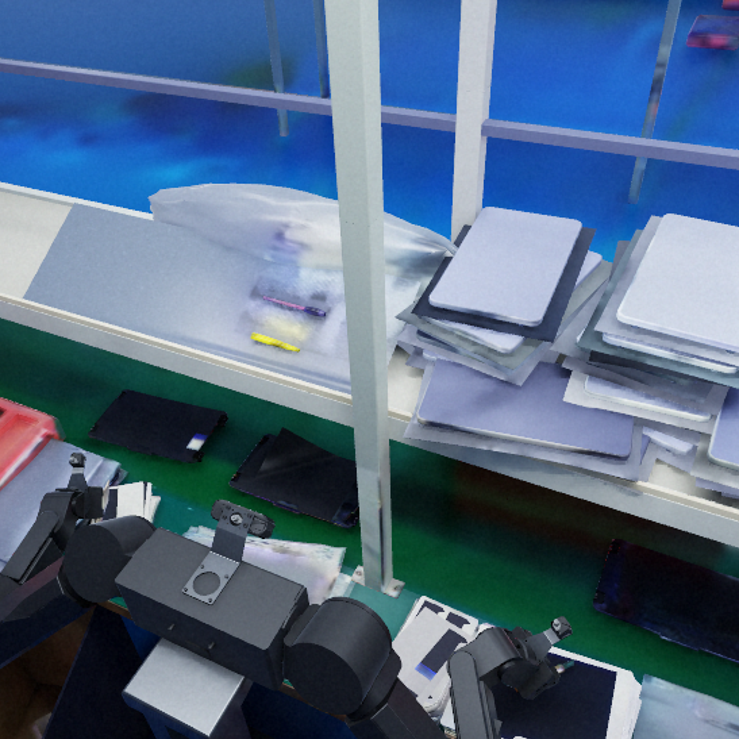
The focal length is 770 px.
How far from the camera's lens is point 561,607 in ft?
5.343

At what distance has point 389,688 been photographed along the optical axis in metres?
1.045

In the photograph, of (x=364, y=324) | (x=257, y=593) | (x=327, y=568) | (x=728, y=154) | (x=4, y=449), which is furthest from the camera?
(x=4, y=449)

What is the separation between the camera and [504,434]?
1.256 metres

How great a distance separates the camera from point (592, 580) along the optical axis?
1.676m

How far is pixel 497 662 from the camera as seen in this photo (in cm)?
122.0

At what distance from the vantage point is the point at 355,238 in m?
1.095

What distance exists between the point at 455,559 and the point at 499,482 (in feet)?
0.827

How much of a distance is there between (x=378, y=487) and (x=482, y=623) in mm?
372

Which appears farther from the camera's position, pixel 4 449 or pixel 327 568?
pixel 4 449

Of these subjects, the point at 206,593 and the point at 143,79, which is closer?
the point at 206,593

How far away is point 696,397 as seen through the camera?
47.93 inches

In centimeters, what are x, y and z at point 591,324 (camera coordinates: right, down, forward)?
(35.3, -7.1, 127.4)

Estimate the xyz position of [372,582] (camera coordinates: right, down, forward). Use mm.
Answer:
(5, 458, 1654)

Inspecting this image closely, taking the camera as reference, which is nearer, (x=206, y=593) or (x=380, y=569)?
(x=206, y=593)

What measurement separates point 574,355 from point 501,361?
0.118 m

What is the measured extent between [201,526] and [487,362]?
834 mm

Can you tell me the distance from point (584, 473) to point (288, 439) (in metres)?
0.872

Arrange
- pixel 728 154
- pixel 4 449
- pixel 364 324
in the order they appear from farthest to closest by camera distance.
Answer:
1. pixel 4 449
2. pixel 728 154
3. pixel 364 324

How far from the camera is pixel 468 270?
1.415m

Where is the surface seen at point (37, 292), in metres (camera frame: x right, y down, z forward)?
(-0.749, -0.174, 1.704)

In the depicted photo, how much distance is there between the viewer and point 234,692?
1.084 m

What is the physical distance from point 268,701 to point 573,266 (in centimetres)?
161.1
